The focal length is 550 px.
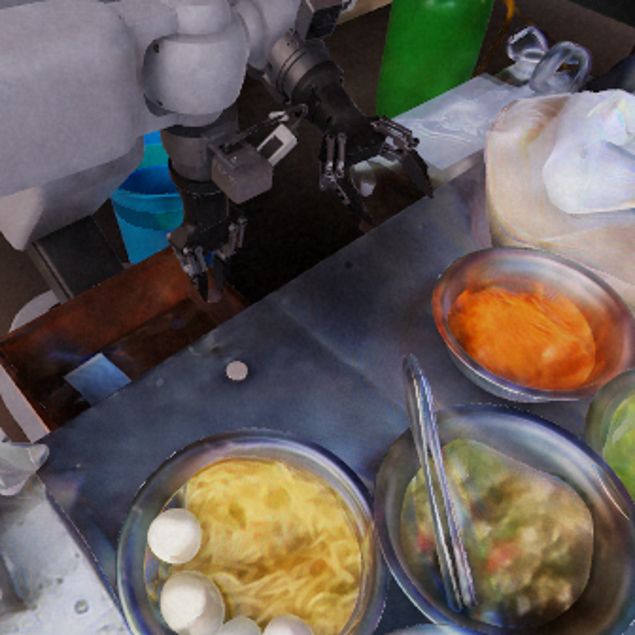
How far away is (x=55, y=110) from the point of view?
387mm

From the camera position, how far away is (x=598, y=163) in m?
0.746

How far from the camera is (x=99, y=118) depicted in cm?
41.6

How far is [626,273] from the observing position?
69.9 centimetres

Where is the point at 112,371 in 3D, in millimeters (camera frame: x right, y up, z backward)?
(-333, -95, -827)

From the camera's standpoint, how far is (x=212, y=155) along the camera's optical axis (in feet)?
1.718

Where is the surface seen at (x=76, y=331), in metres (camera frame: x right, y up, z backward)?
(-0.378, -0.032, -0.806)

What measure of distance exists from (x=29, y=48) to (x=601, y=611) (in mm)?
597

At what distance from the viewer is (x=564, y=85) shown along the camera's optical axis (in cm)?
112.9

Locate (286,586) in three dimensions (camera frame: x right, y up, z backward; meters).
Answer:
(-0.032, -0.238, -0.445)

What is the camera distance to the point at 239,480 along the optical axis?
1.604ft

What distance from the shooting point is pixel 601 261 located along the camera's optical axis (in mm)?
709

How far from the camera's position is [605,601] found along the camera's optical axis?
0.460 meters
